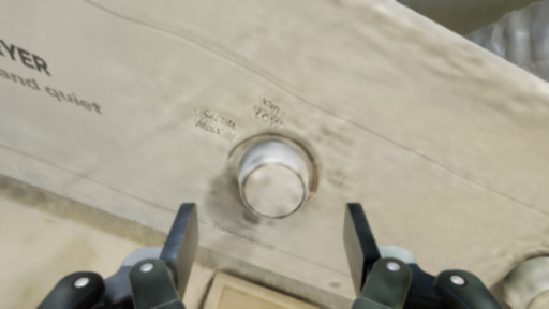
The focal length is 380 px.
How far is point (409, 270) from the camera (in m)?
0.122
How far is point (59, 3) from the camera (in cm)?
17.0
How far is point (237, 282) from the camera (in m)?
0.285
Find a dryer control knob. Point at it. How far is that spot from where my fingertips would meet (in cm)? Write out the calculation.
Where the fingertips would meet: at (270, 213), depth ≈ 17.5 cm
Dryer control knob: at (270, 193), depth ≈ 19.0 cm
Ahead = object depth - fingertip depth = 19.0 - 17.5 = 1.5 cm
Right of the fingertips ≈ 0.0 cm
Down from the fingertips ≈ -0.7 cm
Total distance = sqrt(ahead^2 + right^2 + down^2) = sqrt(1.5^2 + 0.0^2 + (-0.7)^2) = 1.7 cm
